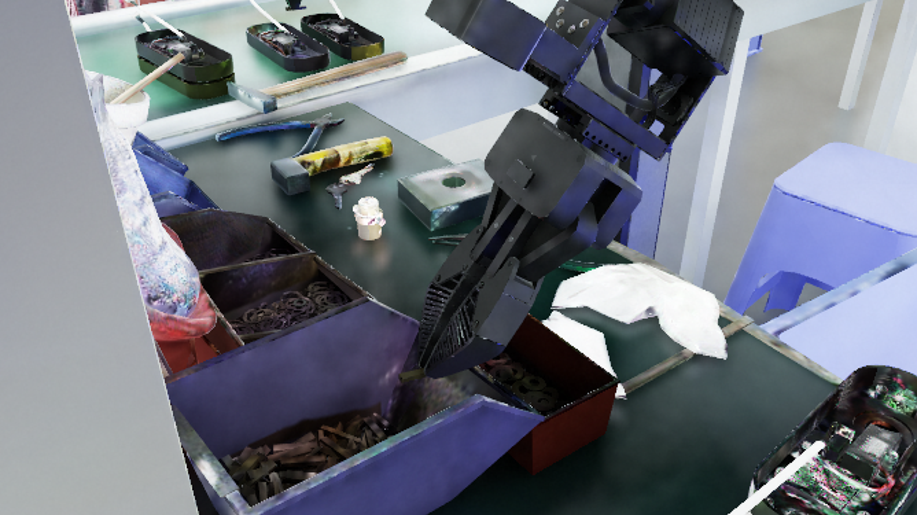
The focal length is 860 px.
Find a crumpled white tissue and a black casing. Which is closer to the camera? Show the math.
Crumpled white tissue: pixel (654, 297), depth: about 74.3 cm
Black casing: pixel (304, 55), depth: about 128.6 cm
Compare the depths: 74.3 < 128.6
Closer: crumpled white tissue
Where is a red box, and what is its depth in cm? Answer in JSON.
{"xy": [573, 379], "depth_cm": 62.9}
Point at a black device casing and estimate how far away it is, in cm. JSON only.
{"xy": [843, 460], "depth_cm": 54.1}
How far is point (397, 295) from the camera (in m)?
0.765
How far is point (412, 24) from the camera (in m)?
1.436
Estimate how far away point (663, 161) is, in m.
1.285
